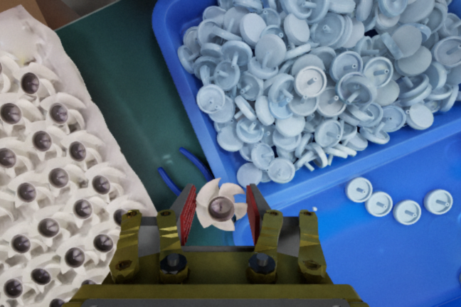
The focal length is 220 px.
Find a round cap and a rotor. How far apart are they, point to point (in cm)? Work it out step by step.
Round cap: pixel (358, 192), depth ≈ 27.4 cm
Rotor: pixel (213, 204), depth ≈ 19.3 cm
Gap across the image ≈ 17.8 cm
Depth gap = 27.4 - 19.3 = 8.1 cm
Distance = √(gap across the image² + depth gap²) = √(17.8² + 8.1²) = 19.6 cm
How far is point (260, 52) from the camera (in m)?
0.22
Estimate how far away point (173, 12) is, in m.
0.24
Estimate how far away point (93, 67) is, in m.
0.27
